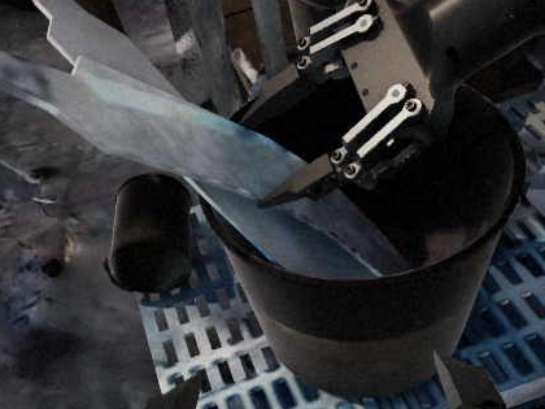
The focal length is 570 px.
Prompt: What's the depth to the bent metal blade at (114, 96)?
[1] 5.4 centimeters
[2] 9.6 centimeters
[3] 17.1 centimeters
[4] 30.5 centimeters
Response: [4]

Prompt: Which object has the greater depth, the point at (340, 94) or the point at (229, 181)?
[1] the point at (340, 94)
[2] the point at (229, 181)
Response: [1]

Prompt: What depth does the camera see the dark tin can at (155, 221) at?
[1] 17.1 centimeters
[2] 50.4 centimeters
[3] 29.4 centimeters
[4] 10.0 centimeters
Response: [2]

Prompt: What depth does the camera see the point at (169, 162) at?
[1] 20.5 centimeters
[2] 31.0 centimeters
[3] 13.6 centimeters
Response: [2]

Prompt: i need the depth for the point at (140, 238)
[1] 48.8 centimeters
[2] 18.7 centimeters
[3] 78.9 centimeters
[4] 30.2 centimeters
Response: [1]

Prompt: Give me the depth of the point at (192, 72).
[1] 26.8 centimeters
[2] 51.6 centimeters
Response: [2]

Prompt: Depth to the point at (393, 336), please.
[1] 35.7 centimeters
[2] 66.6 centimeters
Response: [1]

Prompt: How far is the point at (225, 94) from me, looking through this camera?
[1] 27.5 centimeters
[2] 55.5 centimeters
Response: [2]

